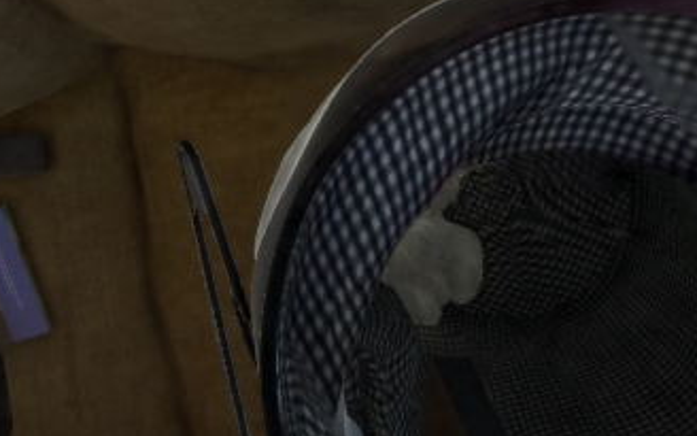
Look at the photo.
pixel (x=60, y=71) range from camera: 66.5 centimetres
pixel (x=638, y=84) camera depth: 34.8 centimetres
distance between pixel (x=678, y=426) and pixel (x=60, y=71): 60.0 centimetres
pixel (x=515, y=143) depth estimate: 39.0 centimetres
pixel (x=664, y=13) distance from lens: 32.0 centimetres
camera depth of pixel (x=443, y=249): 72.8 centimetres
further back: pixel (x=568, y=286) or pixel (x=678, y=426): pixel (x=568, y=286)
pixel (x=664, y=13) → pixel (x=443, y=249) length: 42.5 centimetres
